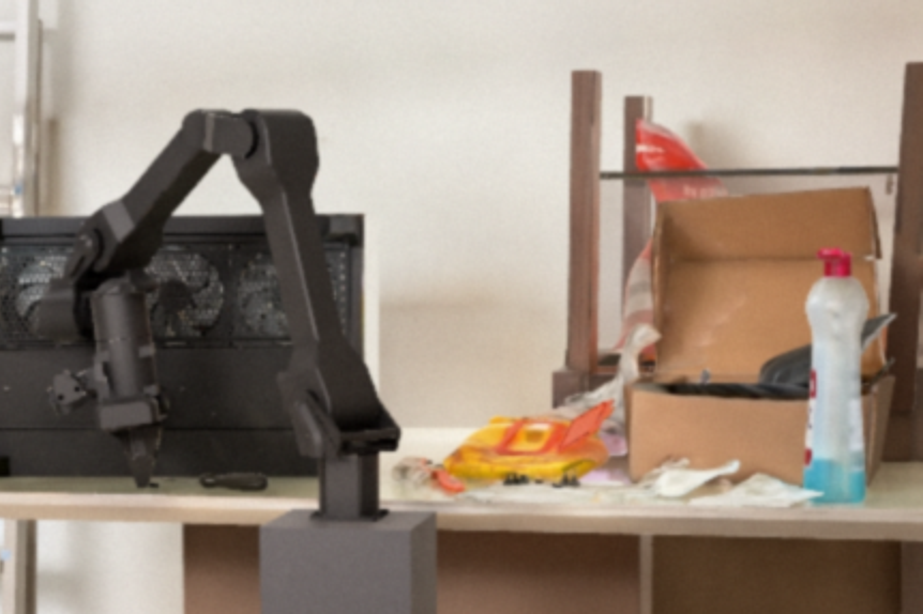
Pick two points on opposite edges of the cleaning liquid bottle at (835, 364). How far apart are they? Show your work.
Physical span ~ 21.5 cm
Endpoints: (834, 502), (837, 278)
Apparent span = sqrt((837 - 834)**2 + (502 - 278)**2) = 224 px
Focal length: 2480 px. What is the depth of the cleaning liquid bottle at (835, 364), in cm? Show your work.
Depth = focal length * physical span / apparent span = 2480 * 21.5 / 224 = 238.0 cm
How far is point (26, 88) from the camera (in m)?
3.480
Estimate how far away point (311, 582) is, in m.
2.268
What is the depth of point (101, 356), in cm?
252.6
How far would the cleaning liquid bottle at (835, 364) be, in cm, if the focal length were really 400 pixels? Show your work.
Depth = focal length * physical span / apparent span = 400 * 21.5 / 224 = 38.4 cm
